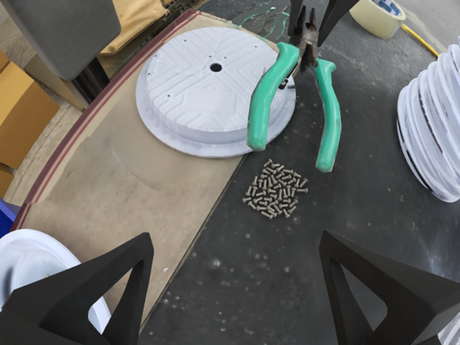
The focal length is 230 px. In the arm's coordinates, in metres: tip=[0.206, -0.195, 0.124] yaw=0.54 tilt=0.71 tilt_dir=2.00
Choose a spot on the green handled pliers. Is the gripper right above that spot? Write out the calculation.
Green handled pliers: at (323, 69)
Going straight down, the gripper lands at: (226, 240)
Offset right in the image ~ 0.070 m
Offset up in the image ~ 0.123 m
Image right, in the arm's axes = (cos(yaw), sin(yaw)) = (cos(0.54), sin(0.54)) = (0.858, 0.514)
Image up, in the arm's axes = (-sin(yaw), cos(yaw)) = (-0.514, 0.858)
Move = offset right * image right + offset up * image up = 0.070 * (0.858, 0.514) + 0.123 * (-0.514, 0.858) = (-0.003, 0.142) m
New position = tip + move = (0.206, -0.195) + (-0.003, 0.142) = (0.203, -0.053) m
Length of the move = sqrt((-0.003)**2 + 0.142**2) = 0.142 m
Lined up (within 0.02 m)? 0.142 >= 0.02, so no
